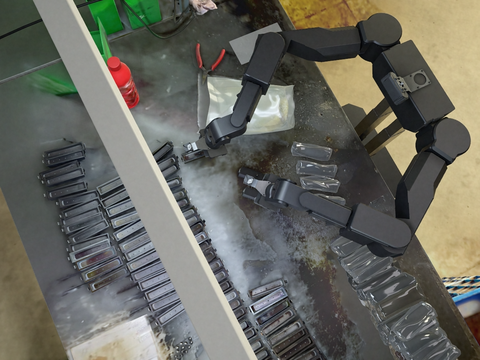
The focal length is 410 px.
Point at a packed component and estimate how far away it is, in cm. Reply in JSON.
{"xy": [323, 152], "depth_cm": 148.4}
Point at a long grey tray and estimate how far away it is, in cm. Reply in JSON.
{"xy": [110, 212], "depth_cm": 137.0}
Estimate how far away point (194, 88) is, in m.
1.54
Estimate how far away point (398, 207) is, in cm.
122.5
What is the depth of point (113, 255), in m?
1.34
